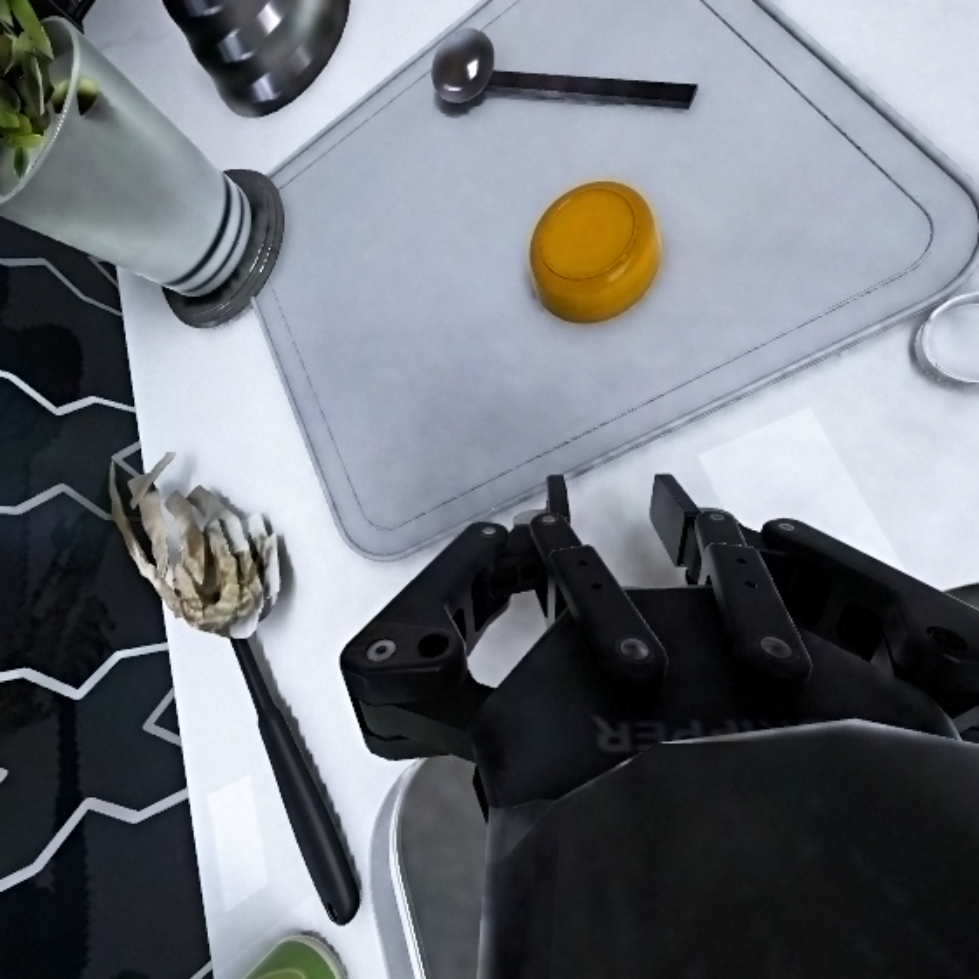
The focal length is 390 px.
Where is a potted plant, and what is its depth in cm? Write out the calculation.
Pixel: (11, 114)
Edges: (16, 223), (92, 44)
Apparent size = sqrt((92 - 16)^2 + (223 - 44)^2) = 194 px
True size: about 11.3 cm
Depth = focal length * true size / apparent size = 390 * 11.3 / 194 = 22.7 cm
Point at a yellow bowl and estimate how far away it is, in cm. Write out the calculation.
Pixel: (613, 225)
Edges: (577, 186), (610, 318)
Apparent size = sqrt((610 - 577)^2 + (318 - 186)^2) = 136 px
True size: about 7.4 cm
Depth = focal length * true size / apparent size = 390 * 7.4 / 136 = 21.2 cm
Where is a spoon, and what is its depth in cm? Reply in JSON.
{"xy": [458, 60], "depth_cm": 26.4}
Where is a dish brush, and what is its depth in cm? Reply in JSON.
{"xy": [212, 585], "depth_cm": 26.3}
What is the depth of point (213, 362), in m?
0.34
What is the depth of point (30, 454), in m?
0.28
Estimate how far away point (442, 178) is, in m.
0.28
